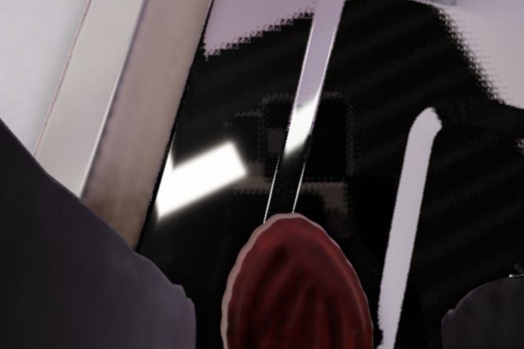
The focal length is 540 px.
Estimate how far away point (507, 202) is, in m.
0.10
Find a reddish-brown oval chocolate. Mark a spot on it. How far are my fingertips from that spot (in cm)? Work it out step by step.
Where the fingertips would meet: pixel (317, 293), depth ≈ 7.9 cm
Reddish-brown oval chocolate: pixel (281, 330), depth ≈ 7.9 cm
Forward = object depth − fingertip depth = 7.9 − 7.9 = 0.0 cm
Right of the fingertips ≈ -0.5 cm
Down from the fingertips ≈ 0.5 cm
Distance = √(forward² + right² + down²) = √(0.0² + (-0.5)² + 0.5²) = 0.7 cm
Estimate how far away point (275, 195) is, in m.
0.10
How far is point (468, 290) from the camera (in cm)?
9.6
